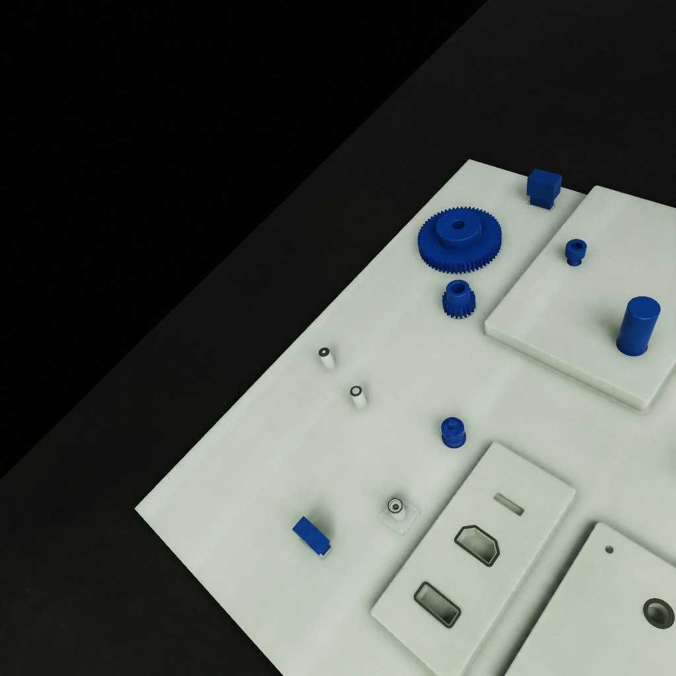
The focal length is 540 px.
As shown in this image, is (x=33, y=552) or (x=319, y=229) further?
(x=319, y=229)

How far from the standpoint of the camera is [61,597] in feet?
1.10

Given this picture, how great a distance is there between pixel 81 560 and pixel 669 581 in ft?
1.09

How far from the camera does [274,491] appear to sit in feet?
1.10

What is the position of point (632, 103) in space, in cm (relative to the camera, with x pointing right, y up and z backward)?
(25.8, 20.5, -47.7)

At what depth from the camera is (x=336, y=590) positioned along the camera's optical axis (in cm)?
29.5

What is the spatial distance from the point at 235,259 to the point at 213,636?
0.966 feet

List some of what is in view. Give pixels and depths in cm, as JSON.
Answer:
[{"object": "large blue gear", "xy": [478, 243], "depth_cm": 40.2}, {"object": "small blue stepped cylinder", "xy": [450, 432], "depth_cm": 31.8}, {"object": "small blue block", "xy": [321, 548], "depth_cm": 29.7}, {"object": "small blue bolt", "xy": [571, 249], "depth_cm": 35.6}]

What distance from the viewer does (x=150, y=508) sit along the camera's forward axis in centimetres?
34.9

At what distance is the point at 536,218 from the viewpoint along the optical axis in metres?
0.42

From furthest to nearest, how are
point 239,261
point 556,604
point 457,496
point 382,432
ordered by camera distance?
point 239,261 > point 382,432 > point 457,496 > point 556,604

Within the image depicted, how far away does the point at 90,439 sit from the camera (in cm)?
40.1

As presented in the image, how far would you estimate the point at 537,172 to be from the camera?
408 millimetres

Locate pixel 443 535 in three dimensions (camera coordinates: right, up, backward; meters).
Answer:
(0.056, -0.105, -0.290)

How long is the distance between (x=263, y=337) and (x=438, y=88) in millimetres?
334

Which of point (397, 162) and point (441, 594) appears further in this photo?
point (397, 162)

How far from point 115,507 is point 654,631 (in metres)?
0.31

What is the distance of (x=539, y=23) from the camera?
23.09 inches
